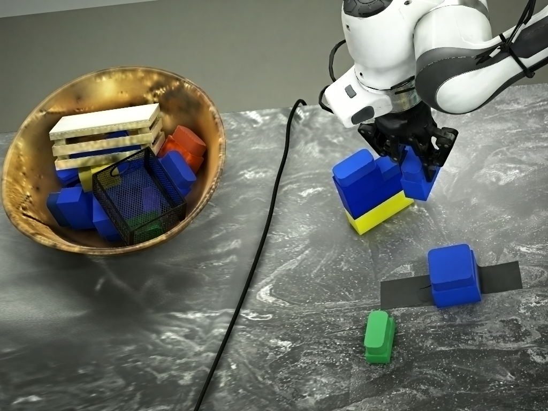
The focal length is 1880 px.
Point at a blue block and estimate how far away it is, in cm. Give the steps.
Pixel: (448, 282)
Endpoints: (448, 246), (458, 304)
Span in the image = sqrt((458 - 448)**2 + (304 - 246)**2) = 59 px
Physical span ~ 8.4 cm
Distance from the camera = focal length * physical span / span in the image = 1880 * 8.4 / 59 = 267.7 cm
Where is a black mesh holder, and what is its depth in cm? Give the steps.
Pixel: (131, 234)
Endpoints: (108, 216), (169, 176)
Span in the image = sqrt((169 - 108)**2 + (216 - 176)**2) = 73 px
Physical span ~ 11.1 cm
Distance from the camera = focal length * physical span / span in the image = 1880 * 11.1 / 73 = 285.9 cm
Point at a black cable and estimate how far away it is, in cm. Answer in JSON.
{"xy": [247, 282], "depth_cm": 275.6}
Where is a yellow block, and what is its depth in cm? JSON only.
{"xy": [376, 214], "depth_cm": 275.1}
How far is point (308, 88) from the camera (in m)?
4.270
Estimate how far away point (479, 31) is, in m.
2.275
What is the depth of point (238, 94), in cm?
431.2
